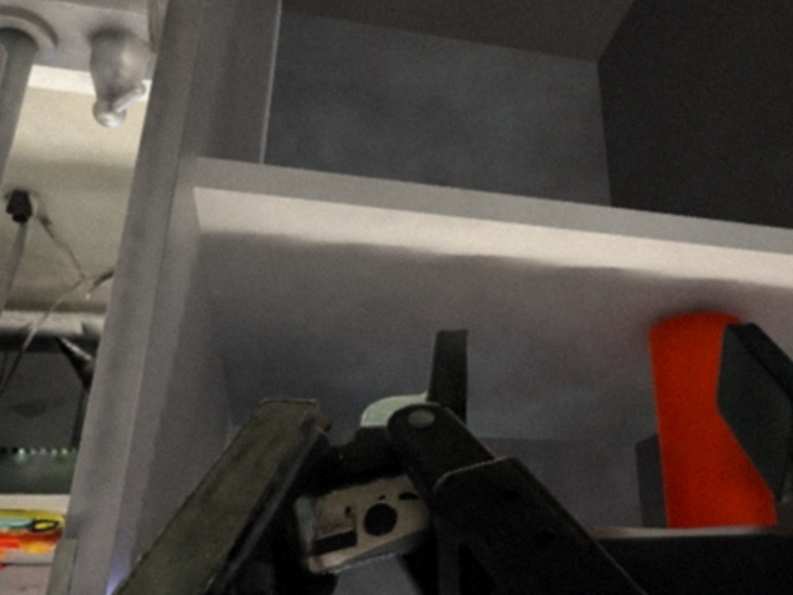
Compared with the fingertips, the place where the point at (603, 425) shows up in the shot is lower.
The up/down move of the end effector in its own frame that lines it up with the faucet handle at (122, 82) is 3.8 cm up.
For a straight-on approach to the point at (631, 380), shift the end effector 4.7 cm right and 8.2 cm down.
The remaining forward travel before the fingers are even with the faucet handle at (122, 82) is 27.0 cm.
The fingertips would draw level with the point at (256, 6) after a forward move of 19.4 cm.
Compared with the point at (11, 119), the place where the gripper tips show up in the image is lower.
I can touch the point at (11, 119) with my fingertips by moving 26.1 cm left, 2.2 cm up and 24.1 cm forward.
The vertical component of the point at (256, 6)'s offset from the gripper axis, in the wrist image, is 7.6 cm up.
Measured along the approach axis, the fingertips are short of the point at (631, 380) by 15.1 cm.
